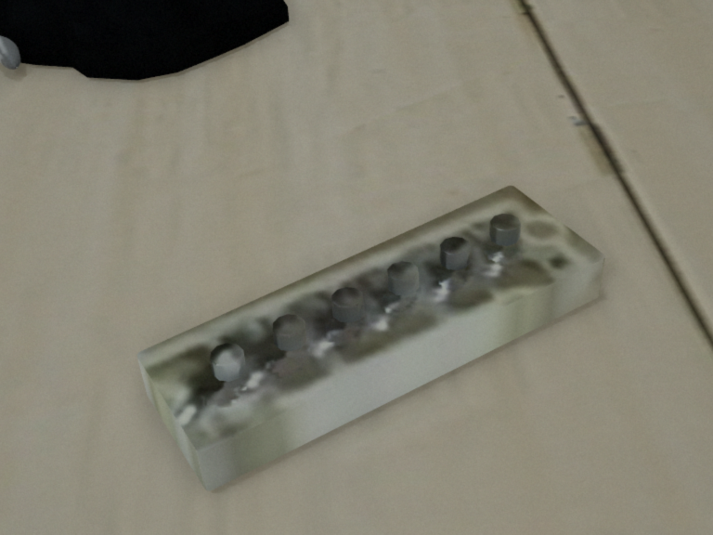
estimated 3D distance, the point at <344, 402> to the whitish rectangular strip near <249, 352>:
19 mm
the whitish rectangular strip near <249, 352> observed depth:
173 mm
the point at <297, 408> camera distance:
163 mm
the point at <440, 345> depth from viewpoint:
175 mm
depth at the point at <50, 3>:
276 mm
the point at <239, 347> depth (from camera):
167 mm
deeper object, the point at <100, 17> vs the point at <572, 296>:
the point at <100, 17>
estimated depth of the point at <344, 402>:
169 mm
